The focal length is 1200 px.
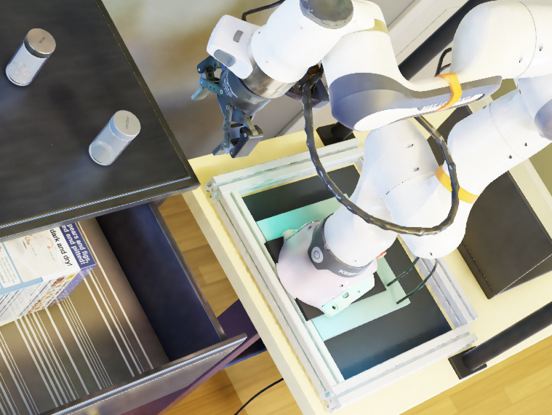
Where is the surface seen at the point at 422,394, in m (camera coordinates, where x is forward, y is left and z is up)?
(2.370, -0.288, -0.368)

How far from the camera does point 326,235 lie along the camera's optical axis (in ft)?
7.086

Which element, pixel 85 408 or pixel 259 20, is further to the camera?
pixel 259 20

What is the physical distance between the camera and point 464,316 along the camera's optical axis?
2477 millimetres

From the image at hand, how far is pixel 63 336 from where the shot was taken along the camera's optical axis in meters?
1.855

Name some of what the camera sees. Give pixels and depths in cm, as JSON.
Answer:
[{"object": "clear jar", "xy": [102, 146], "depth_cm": 176.9}]

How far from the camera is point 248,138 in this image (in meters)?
1.683

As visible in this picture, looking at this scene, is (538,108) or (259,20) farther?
(259,20)

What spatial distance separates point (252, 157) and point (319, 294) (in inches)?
14.37

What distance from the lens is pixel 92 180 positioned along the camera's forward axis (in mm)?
1780

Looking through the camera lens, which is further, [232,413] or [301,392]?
[232,413]

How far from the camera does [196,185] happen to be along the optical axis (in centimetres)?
189.6

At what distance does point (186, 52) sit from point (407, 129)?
823 mm

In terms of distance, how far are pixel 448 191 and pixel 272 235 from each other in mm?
443

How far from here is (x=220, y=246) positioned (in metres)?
2.289

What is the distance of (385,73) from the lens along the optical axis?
61.42 inches

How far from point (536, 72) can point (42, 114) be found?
0.727 m

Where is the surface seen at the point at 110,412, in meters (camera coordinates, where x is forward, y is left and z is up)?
(1.788, 0.248, -0.307)
